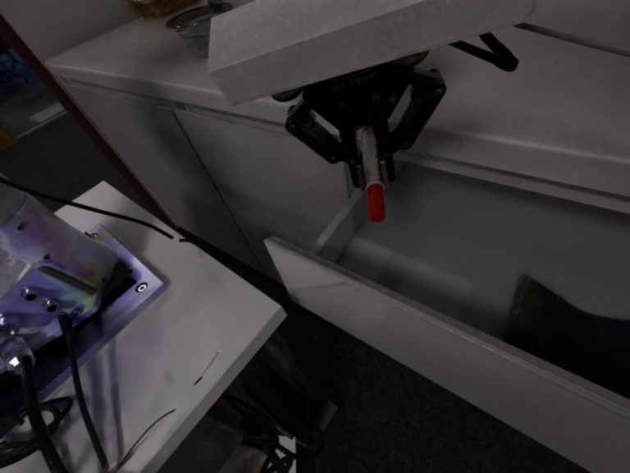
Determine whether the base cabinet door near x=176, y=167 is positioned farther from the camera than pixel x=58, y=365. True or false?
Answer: True.
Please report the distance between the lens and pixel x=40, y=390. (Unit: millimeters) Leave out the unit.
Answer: 360
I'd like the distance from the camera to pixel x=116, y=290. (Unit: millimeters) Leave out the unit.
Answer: 425
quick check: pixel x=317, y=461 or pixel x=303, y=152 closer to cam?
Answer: pixel x=303, y=152
